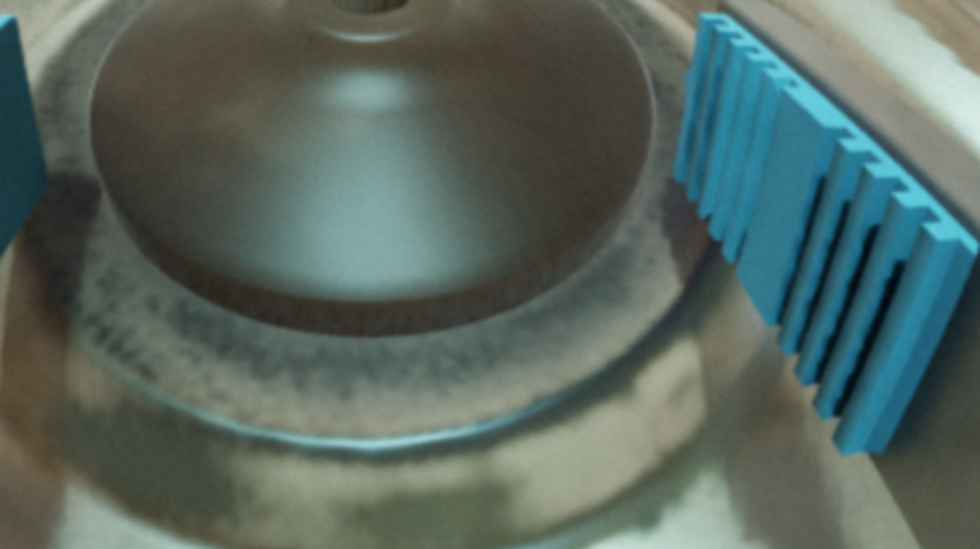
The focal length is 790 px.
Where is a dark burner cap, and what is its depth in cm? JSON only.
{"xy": [324, 105], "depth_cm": 9.2}
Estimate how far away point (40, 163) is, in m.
0.084
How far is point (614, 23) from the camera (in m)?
0.117
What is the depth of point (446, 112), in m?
0.093
